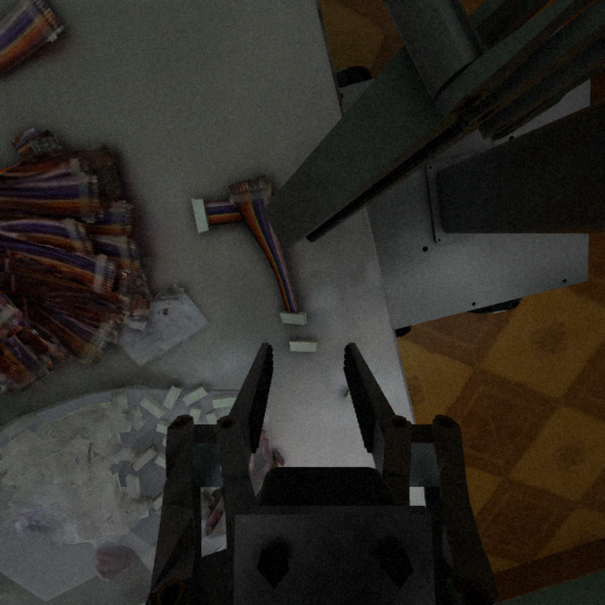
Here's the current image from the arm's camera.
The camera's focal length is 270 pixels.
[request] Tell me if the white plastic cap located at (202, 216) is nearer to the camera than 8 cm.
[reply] no
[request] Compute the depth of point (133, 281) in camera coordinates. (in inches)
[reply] approximately 7.6 in
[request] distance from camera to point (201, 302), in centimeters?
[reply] approximately 20.8 cm
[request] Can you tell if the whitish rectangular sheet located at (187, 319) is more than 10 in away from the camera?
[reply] no
